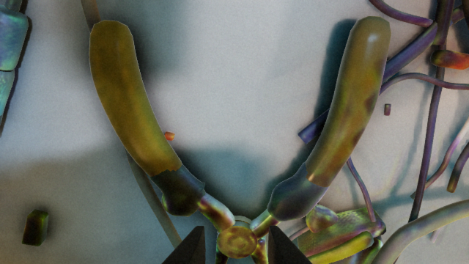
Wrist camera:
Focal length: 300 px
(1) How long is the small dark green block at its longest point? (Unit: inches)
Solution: 0.8 in
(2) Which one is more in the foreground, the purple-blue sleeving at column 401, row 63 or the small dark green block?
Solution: The purple-blue sleeving
